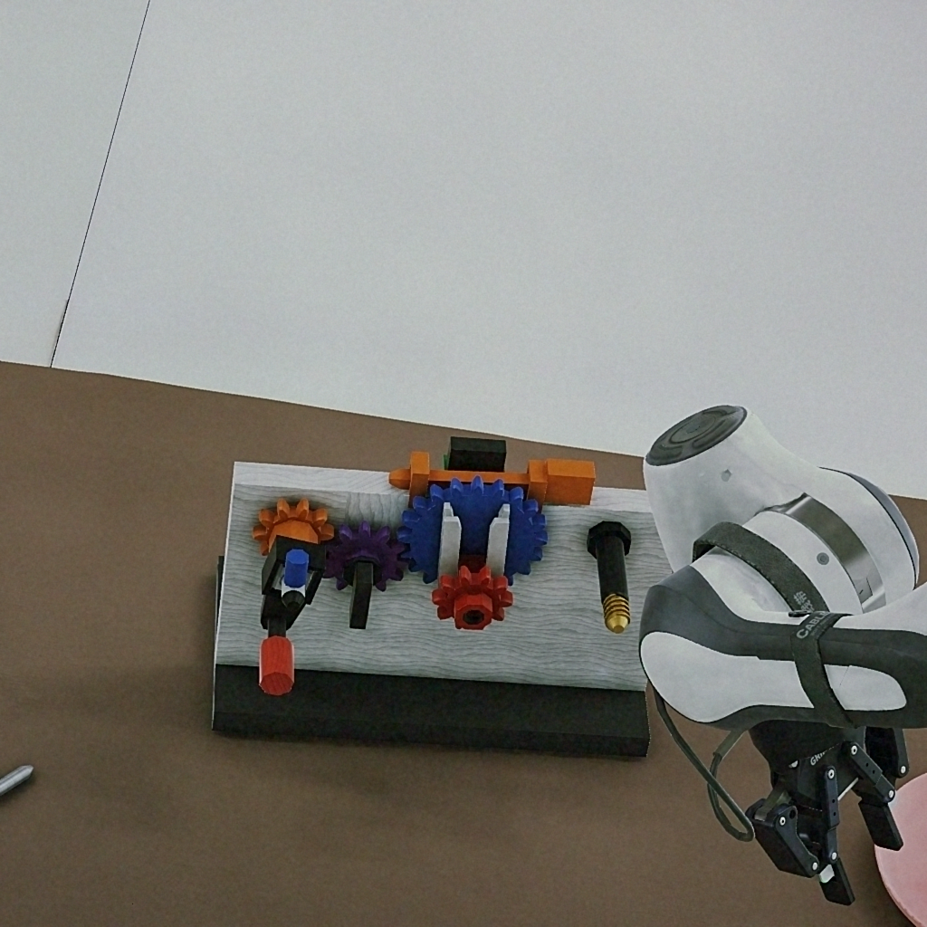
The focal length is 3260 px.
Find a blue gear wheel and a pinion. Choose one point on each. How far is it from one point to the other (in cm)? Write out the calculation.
Blue gear wheel: at (463, 523), depth ≈ 230.9 cm
Pinion: at (295, 519), depth ≈ 230.1 cm
Offset in the image plane ≈ 11.9 cm
Depth offset = 230.9 − 230.1 = 0.8 cm
Distance = √(offset in the image plane² + depth offset²) = √(11.9² + 0.8²) = 11.9 cm
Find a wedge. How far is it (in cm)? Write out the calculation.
Position in the image: (562, 477)
Edge pixels: (546, 480), (593, 483)
Apparent size = √((593 − 546)² + (483 − 480)²) = 47 px
Real size ≈ 3.4 cm
Depth = focal length × real size / apparent size = 3260 × 3.4 / 47 = 235.8 cm
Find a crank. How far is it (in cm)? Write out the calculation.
Position in the image: (275, 680)
Edge pixels: (260, 686), (302, 540)
Apparent size = √((302 − 260)² + (686 − 540)²) = 152 px
Real size ≈ 10.8 cm
Depth = focal length × real size / apparent size = 3260 × 10.8 / 152 = 231.6 cm
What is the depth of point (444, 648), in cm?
240.7
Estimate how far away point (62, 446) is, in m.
2.606
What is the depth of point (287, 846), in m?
2.305
